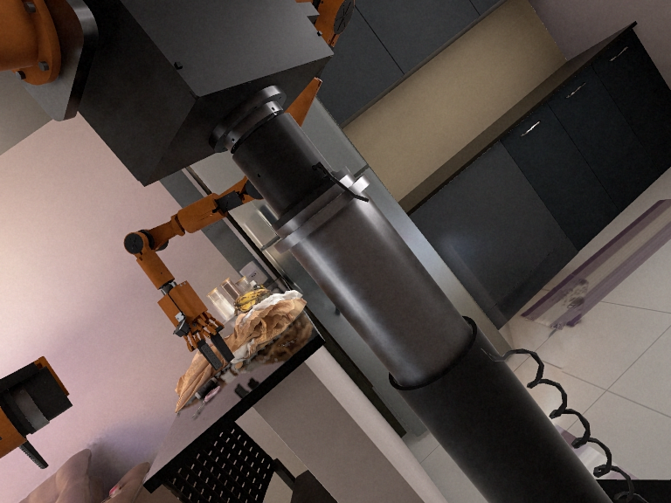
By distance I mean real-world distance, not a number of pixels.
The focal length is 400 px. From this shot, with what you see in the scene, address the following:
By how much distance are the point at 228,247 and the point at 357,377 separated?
944mm

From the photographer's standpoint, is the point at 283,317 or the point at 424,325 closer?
the point at 424,325

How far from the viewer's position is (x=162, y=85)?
0.40 m

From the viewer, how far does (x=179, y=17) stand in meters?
0.41

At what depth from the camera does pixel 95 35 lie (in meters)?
0.37

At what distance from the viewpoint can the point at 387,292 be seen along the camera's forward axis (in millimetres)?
520

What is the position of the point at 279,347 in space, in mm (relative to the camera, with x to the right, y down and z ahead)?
(-118, 200, 840)

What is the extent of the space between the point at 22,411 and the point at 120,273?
2303mm

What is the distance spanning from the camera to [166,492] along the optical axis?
7.492 ft

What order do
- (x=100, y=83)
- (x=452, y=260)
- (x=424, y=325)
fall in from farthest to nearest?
(x=452, y=260), (x=424, y=325), (x=100, y=83)

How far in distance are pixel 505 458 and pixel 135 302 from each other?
2.48m

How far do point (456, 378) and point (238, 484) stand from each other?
1178mm

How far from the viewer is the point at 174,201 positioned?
8.417 feet

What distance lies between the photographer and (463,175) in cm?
234.1

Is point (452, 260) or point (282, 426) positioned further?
point (452, 260)

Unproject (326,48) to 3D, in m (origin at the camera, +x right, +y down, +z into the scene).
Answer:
(-0.013, -0.292, 0.577)

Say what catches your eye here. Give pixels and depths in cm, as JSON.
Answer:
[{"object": "tall glass jar", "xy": [217, 299], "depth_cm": 185.8}]

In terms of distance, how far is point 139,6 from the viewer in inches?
15.17
